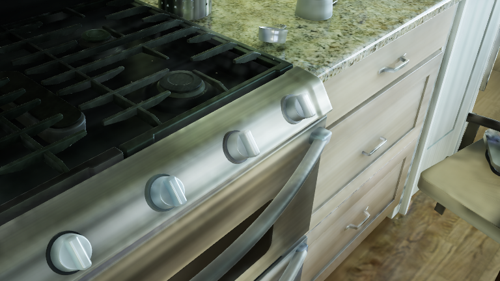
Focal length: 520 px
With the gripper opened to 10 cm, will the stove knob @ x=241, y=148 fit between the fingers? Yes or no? Yes.
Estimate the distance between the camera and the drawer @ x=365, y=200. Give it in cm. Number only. 157.1
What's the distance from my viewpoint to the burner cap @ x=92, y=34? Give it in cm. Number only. 103.7
